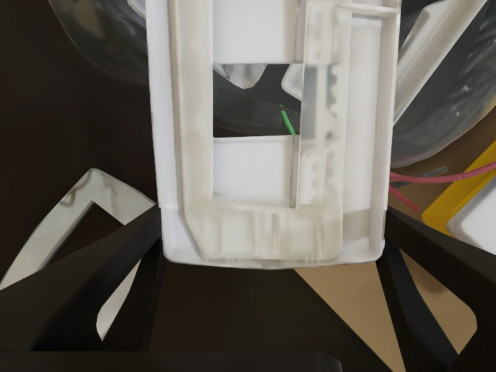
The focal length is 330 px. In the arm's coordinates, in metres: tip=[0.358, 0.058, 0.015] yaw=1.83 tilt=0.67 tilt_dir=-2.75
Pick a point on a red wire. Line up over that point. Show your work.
Red wire: at (490, 167)
Where the gripper would land: (273, 210)
Gap right in the picture ≈ 0.098 m
Gap up in the picture ≈ 0.022 m
Picture right, in the arm's axes = (cos(yaw), sin(yaw)) = (cos(1.83), sin(1.83)) = (-0.256, 0.967)
Picture up, in the arm's axes = (-sin(yaw), cos(yaw)) = (-0.967, -0.256)
Move = gap right · picture right + gap up · picture up = 0.098 · (-0.256, 0.967) + 0.022 · (-0.967, -0.256) = (-0.046, 0.089) m
New position = tip + move = (0.358, 0.058) + (-0.046, 0.089) = (0.312, 0.147) m
Length of the move = √((-0.046)² + 0.089²) = 0.100 m
Lined up already (within 0.02 m)? 0.100 ≥ 0.02, so no
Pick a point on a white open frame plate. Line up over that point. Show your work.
White open frame plate: at (39, 248)
Where the gripper would land: (273, 210)
Gap right in the picture ≈ -0.162 m
Gap up in the picture ≈ -0.026 m
Picture right, in the arm's axes = (cos(yaw), sin(yaw)) = (cos(1.83), sin(1.83)) = (-0.256, 0.967)
Picture up, in the arm's axes = (-sin(yaw), cos(yaw)) = (-0.967, -0.256)
Move = gap right · picture right + gap up · picture up = -0.162 · (-0.256, 0.967) + (-0.026) · (-0.967, -0.256) = (0.067, -0.150) m
New position = tip + move = (0.358, 0.058) + (0.067, -0.150) = (0.425, -0.092) m
Length of the move = √(0.067² + (-0.150)²) = 0.164 m
Lined up already (within 0.02 m)? 0.164 ≥ 0.02, so no
